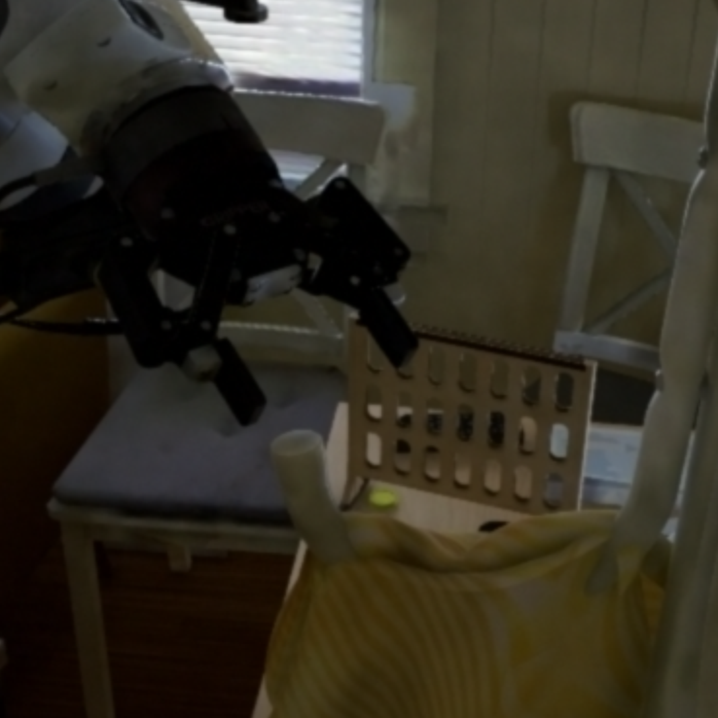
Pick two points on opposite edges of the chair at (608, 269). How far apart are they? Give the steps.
Actual size ≈ 41.5 cm
Opposite edges: (591, 357), (641, 111)
Apparent size = √((641 − 591)² + (357 − 111)²) = 251 px
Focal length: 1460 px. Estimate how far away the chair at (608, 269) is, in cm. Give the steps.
Depth = focal length × actual size / apparent size = 1460 × 41.5 / 251 = 241.4 cm
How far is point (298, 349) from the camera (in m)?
2.38
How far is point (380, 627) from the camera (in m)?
0.52
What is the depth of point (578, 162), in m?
2.33
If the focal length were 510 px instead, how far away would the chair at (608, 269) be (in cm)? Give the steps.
Depth = focal length × actual size / apparent size = 510 × 41.5 / 251 = 84.3 cm
